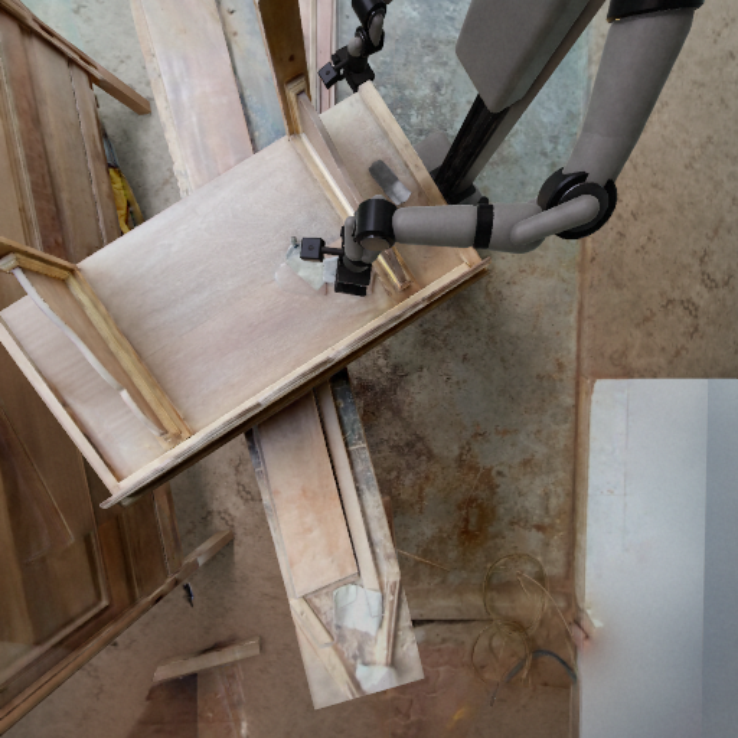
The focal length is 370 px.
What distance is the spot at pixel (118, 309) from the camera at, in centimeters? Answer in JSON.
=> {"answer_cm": 84.2}
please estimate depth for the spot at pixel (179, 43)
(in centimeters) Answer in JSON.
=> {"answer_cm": 84.5}
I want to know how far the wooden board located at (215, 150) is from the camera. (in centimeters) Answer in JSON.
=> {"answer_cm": 85.9}
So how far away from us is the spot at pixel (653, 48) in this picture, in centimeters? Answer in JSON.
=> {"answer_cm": 38.9}
